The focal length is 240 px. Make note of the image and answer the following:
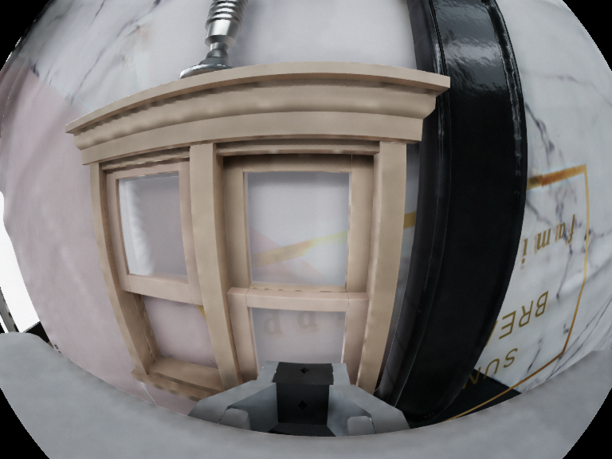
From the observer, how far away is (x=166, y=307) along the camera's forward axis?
0.107 m

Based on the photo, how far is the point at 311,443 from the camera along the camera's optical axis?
2.8 cm

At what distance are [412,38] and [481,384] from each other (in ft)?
0.695

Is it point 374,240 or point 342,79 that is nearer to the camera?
point 342,79

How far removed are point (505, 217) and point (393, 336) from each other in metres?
0.075

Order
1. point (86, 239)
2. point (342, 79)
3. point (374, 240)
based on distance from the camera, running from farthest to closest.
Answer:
point (86, 239)
point (374, 240)
point (342, 79)

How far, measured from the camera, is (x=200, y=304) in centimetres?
8.9

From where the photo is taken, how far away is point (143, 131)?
6.9 centimetres

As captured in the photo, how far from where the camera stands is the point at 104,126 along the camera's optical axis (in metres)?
0.067

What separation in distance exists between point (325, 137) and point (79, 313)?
217mm

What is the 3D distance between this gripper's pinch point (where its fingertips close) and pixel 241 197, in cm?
7.2

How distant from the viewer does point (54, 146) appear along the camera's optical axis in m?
0.092

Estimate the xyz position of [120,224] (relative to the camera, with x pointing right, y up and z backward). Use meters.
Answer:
(-0.087, 0.002, -0.087)

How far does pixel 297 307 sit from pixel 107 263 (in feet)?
0.304

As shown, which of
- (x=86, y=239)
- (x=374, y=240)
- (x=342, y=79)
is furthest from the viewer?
(x=86, y=239)

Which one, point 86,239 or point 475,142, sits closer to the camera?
point 475,142

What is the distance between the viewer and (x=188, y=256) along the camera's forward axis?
8.5 cm

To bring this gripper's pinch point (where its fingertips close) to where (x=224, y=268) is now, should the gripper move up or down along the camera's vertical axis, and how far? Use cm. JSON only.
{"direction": "up", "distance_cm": 4.1}

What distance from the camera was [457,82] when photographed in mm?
63

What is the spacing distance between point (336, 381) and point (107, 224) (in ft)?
0.383

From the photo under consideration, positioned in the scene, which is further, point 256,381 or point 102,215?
point 102,215

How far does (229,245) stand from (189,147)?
1.57 inches

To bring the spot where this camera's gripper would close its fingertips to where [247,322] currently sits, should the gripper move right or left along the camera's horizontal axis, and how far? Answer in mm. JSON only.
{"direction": "left", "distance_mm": 24}

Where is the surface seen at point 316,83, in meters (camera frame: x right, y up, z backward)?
(0.003, 0.043, -0.060)

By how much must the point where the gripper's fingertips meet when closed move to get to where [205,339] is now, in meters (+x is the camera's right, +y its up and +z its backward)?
(-0.053, -0.003, -0.031)

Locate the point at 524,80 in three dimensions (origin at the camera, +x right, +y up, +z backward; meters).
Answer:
(0.117, 0.079, -0.069)

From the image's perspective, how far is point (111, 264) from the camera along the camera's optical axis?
8.7 centimetres
